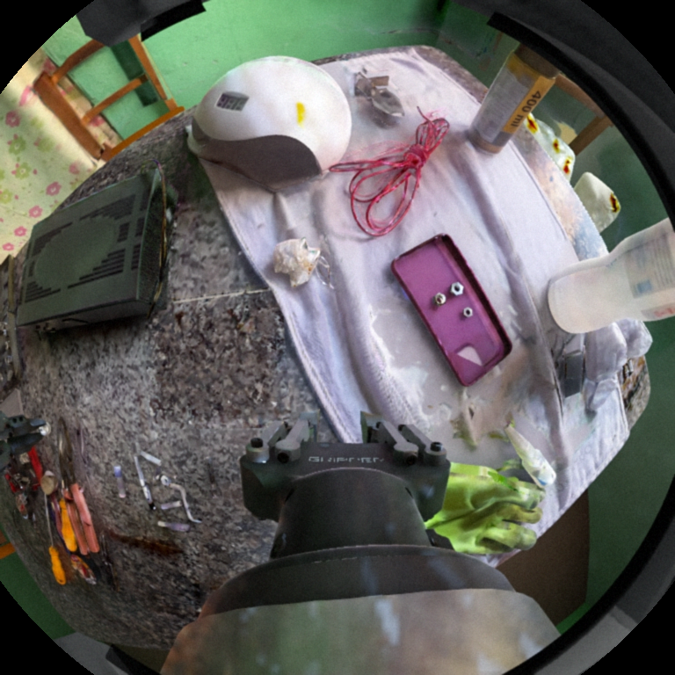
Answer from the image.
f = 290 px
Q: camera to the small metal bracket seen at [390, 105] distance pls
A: 30.2 centimetres
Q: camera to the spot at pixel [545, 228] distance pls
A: 31.1 centimetres
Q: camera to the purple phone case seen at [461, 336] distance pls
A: 29.0 centimetres
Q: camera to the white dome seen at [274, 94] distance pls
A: 20.6 centimetres
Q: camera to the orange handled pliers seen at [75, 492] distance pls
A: 24.2 centimetres
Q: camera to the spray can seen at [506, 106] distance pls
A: 22.6 centimetres
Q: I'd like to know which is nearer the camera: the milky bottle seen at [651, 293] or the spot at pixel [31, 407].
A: the milky bottle seen at [651, 293]
